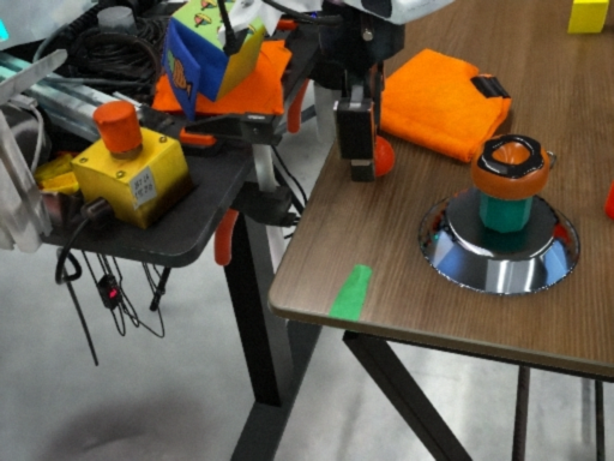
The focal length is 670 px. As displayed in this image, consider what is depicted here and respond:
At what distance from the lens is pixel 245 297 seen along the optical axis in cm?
103.2

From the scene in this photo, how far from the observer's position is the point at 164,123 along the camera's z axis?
2.385ft

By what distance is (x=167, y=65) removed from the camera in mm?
724

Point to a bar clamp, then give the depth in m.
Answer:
[234,126], 0.681 m

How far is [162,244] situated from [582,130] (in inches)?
17.24

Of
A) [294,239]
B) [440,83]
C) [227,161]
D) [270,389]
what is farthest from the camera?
[270,389]

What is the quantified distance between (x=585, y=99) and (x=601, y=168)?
12.5cm

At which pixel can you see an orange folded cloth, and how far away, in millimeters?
[437,103], 712 millimeters

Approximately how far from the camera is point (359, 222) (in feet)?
2.012

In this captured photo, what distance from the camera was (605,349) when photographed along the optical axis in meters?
0.490

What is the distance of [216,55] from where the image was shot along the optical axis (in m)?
0.685

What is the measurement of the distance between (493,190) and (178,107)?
1.224 ft

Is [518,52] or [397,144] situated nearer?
[397,144]

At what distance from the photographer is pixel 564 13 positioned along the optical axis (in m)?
0.881

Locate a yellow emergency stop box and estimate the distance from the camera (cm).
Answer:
[120, 166], 60.7 cm

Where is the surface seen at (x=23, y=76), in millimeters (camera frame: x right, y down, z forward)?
(-269, -146, 635)

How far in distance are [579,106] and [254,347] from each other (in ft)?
2.109

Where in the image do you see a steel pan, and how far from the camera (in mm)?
(446, 238), 561 mm

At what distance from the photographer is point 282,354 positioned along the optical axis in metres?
1.189

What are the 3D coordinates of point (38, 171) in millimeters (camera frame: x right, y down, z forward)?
(-272, -60, 680)

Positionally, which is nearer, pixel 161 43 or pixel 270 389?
pixel 161 43
